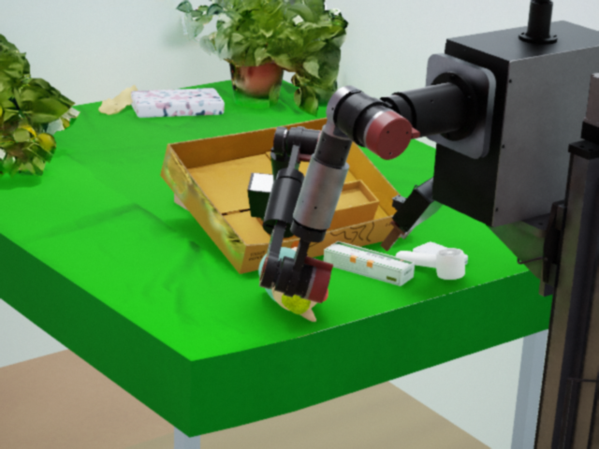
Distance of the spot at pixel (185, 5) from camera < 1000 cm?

yep

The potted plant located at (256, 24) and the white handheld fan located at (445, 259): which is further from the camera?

the potted plant

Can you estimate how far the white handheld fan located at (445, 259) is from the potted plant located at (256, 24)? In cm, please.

approximately 112 cm

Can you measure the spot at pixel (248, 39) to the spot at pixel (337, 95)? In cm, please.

approximately 157 cm

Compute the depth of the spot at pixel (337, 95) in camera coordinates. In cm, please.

approximately 244 cm

